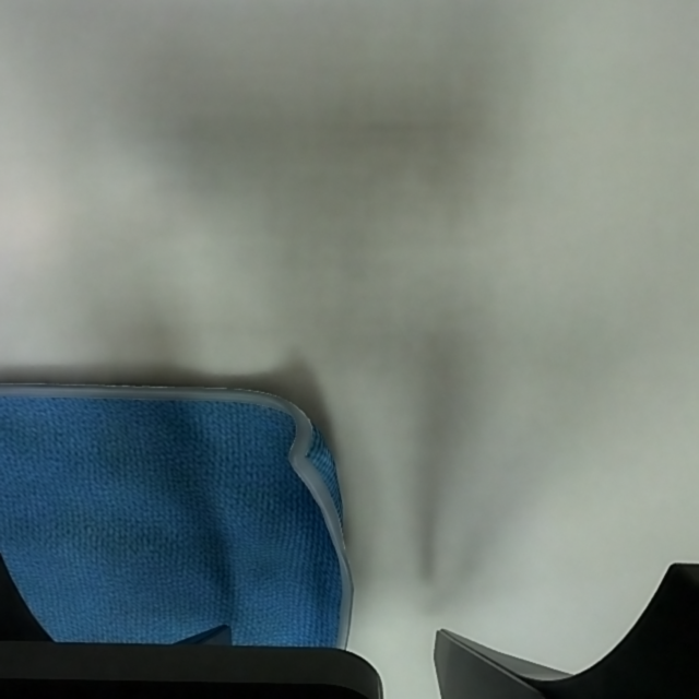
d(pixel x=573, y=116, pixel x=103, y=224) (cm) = 12.0
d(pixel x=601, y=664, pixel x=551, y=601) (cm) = 10.9
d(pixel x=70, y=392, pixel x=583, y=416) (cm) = 14.6
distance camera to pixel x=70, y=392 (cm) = 12.6
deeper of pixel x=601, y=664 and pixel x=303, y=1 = pixel x=303, y=1
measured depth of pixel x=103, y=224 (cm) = 11.7
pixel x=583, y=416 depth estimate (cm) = 13.3
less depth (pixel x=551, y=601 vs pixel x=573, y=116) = pixel x=573, y=116
